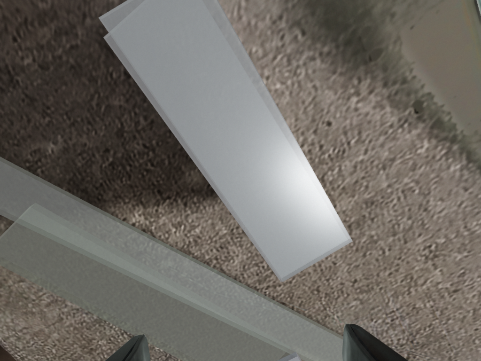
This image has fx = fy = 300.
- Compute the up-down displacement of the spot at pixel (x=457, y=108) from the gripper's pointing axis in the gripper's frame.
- Up: 2.4 inches.
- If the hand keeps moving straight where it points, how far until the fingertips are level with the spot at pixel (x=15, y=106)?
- Approximately 3.0 inches.
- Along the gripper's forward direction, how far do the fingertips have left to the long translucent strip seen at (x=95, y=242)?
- Approximately 2.6 inches.
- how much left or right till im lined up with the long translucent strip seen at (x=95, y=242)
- Left: 2.7 inches.
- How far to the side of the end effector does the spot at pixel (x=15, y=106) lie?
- Left: 3.9 inches.
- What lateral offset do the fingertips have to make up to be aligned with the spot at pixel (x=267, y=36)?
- Right: 0.5 inches.
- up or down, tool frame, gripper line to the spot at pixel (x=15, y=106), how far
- Up: 2.5 inches.
